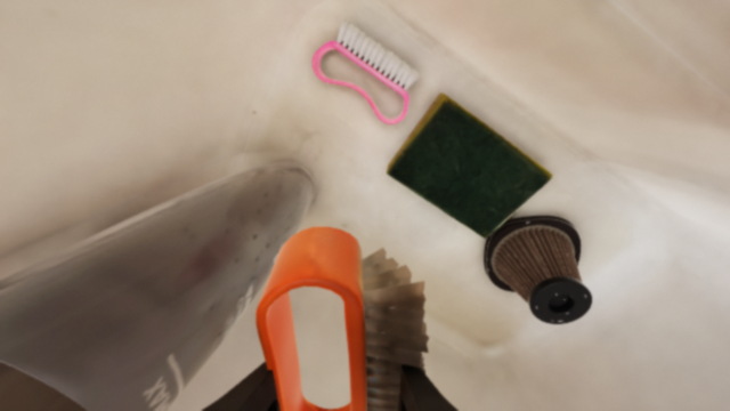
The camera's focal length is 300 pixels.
less depth (the pink brush located at (365, 58) vs the orange scrub brush located at (376, 320))	The orange scrub brush
depth of the point at (405, 282)	8.5 cm
less depth (the point at (689, 152) vs the point at (322, 152))	The point at (689, 152)
depth at the point at (155, 162)	18.6 cm
